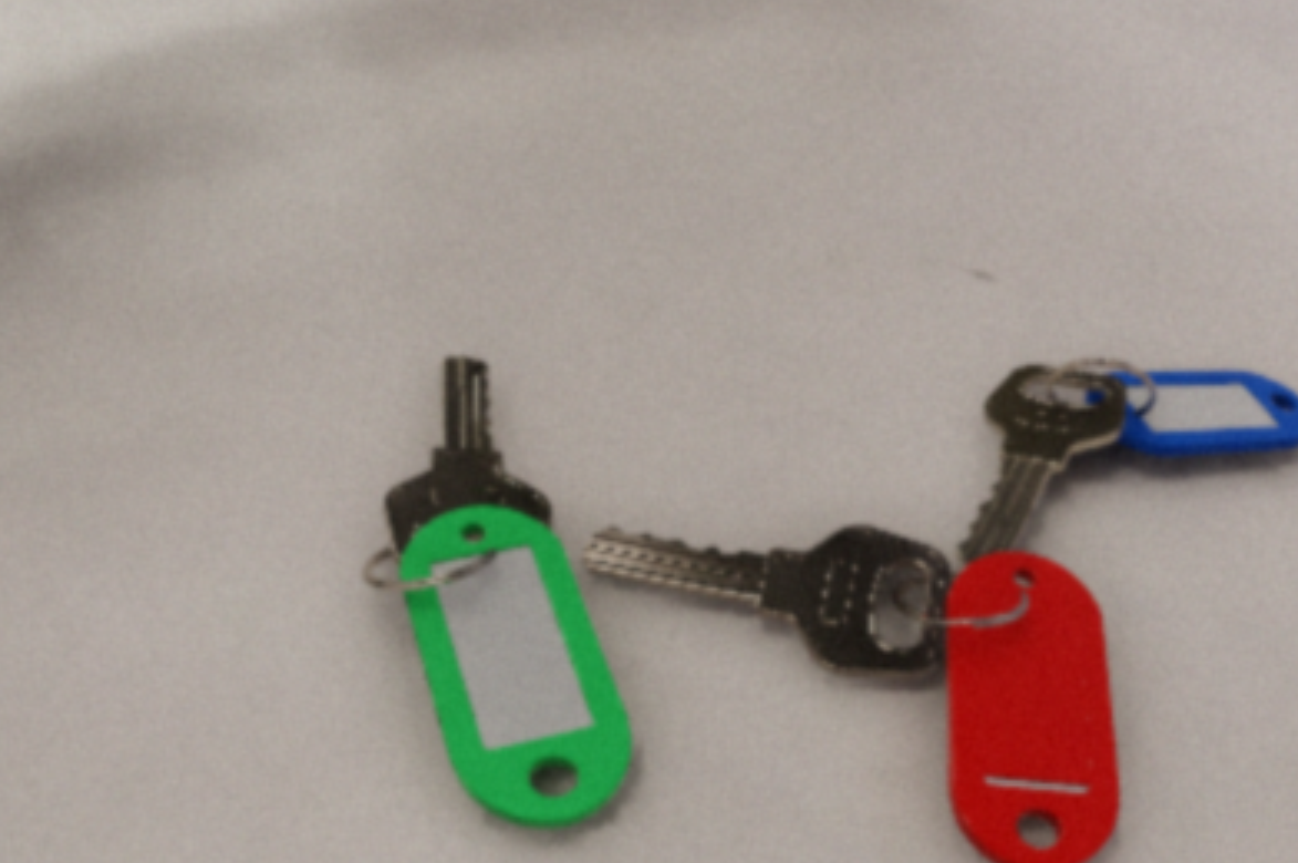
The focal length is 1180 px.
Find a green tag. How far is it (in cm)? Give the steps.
Position in the image: (499, 622)
Endpoints: (432, 690), (597, 643)
Size in pixels = sqrt((597 - 432)**2 + (690 - 643)**2) = 172 px
Physical size ~ 2.2 cm
Depth = focal length * physical size / size in pixels = 1180 * 2.2 / 172 = 15.1 cm
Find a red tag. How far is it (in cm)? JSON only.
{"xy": [1054, 755], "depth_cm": 13.7}
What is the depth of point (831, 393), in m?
0.199
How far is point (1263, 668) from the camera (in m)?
0.152
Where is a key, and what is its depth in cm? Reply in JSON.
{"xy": [844, 565], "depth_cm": 16.2}
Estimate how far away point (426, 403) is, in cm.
19.6
